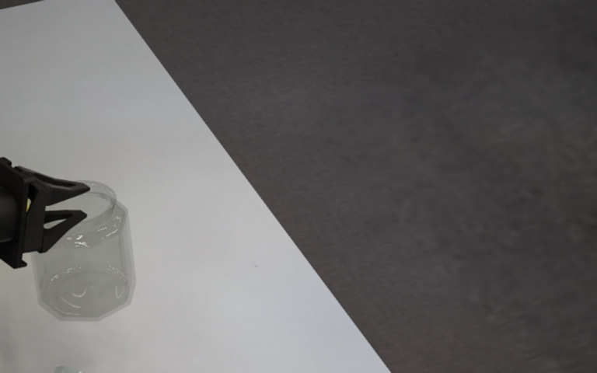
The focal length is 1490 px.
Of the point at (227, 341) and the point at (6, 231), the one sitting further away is the point at (227, 341).
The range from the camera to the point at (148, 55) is 7.8 ft.
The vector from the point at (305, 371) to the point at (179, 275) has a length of 0.8 ft.
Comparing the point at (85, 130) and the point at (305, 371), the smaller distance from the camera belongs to the point at (305, 371).
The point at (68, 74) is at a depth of 7.6 ft.
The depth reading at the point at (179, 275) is 6.1 ft.
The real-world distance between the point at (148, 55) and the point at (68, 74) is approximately 0.4 ft.
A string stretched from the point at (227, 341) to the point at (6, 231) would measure 1.1 ft.
